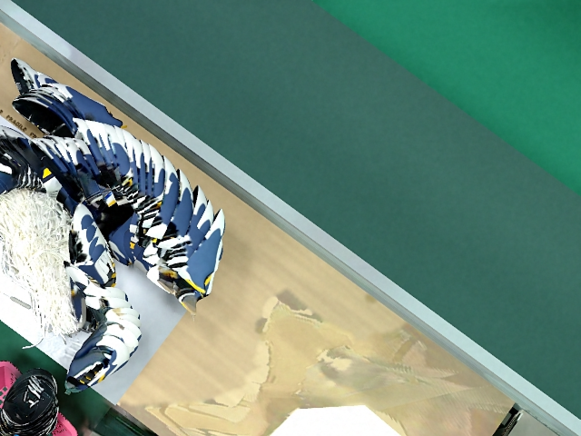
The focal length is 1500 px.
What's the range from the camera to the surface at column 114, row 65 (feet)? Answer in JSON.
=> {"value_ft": 15.4}
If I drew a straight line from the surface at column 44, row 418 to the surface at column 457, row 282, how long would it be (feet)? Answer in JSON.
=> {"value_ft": 4.7}
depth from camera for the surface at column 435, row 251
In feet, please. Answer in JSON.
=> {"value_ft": 15.3}
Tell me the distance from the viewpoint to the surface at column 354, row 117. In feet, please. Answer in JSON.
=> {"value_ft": 15.5}
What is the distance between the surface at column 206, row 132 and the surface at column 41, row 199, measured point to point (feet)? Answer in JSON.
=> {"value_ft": 1.8}
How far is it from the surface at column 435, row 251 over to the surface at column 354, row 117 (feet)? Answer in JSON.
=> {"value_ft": 1.6}
